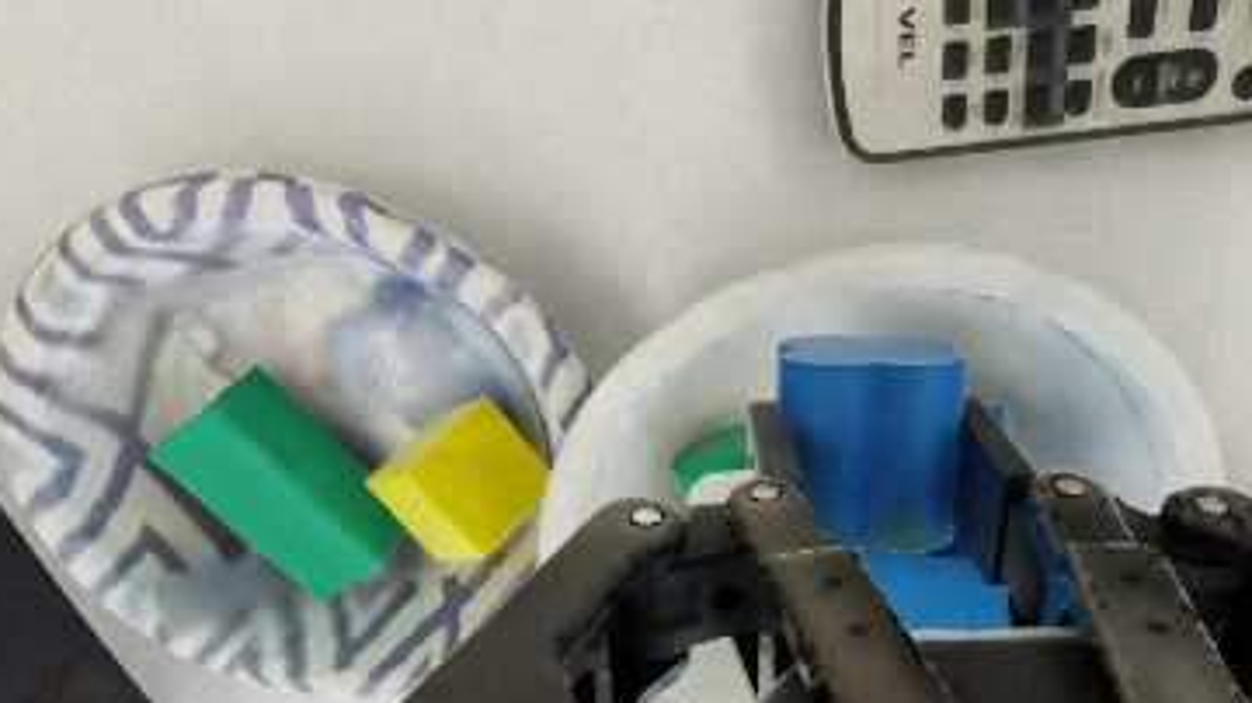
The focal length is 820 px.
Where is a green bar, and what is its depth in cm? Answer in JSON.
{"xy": [328, 513], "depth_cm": 22.1}
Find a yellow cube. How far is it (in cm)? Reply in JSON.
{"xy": [460, 485], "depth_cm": 20.5}
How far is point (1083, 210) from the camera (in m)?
0.211
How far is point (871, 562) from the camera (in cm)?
18.5
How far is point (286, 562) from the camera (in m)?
0.227
